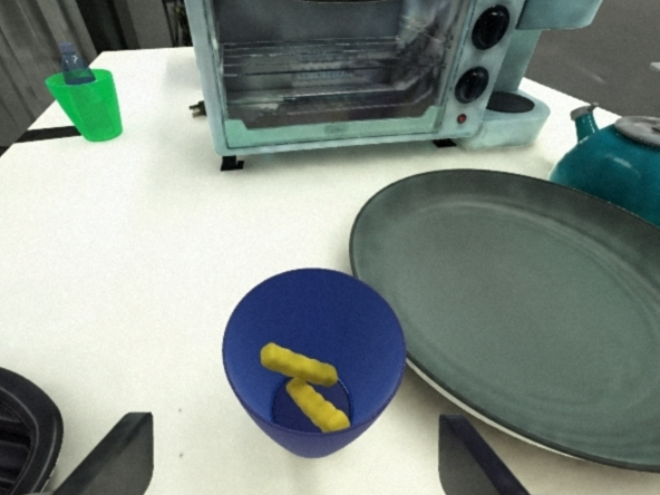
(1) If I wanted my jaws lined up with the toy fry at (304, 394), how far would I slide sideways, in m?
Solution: right: 0.004 metres
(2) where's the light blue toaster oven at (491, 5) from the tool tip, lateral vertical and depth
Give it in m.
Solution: right: 0.184 metres, up: 0.273 metres and forward: 0.215 metres
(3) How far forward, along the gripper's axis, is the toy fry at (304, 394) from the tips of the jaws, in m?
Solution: around 0.063 metres
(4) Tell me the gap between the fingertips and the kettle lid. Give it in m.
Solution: around 0.380 metres
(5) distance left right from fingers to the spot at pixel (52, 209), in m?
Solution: left: 0.262 metres
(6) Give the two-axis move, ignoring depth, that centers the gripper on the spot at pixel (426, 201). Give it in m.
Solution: right: 0.126 metres and up: 0.085 metres
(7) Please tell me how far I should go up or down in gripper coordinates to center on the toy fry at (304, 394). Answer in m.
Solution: down: 0.027 metres
